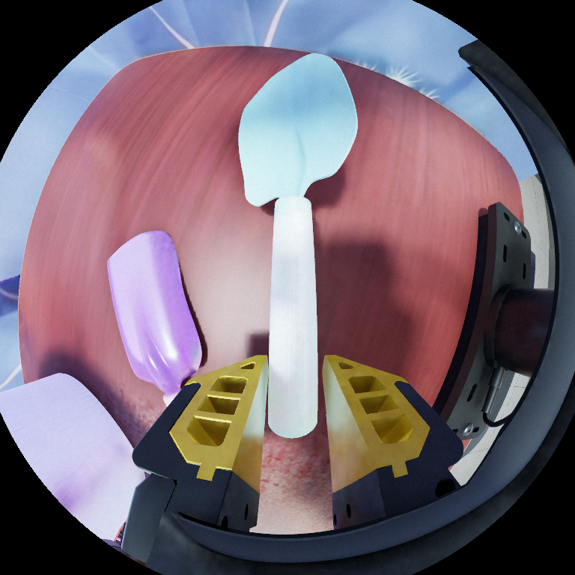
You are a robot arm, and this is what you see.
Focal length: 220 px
- estimated 3D distance, the pale blue utensil at (287, 121) to the purple pink scoop at (133, 269): 129 mm
- range to the purple pink scoop at (133, 269): 117 mm
- the pale blue utensil at (287, 121) depth estimate: 90 mm
- the point at (123, 457) camera distance: 107 mm
